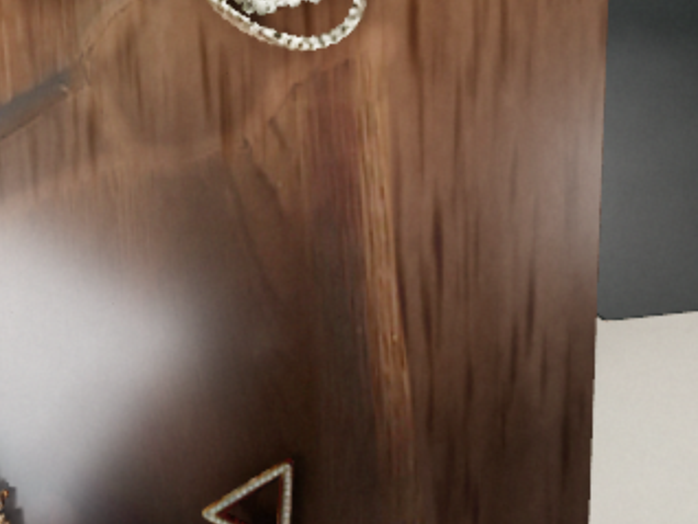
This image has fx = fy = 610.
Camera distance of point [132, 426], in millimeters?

143 millimeters

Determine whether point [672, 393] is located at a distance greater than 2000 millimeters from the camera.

no

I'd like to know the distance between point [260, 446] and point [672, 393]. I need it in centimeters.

96 centimeters

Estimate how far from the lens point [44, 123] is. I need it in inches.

5 inches

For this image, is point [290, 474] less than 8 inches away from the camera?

yes

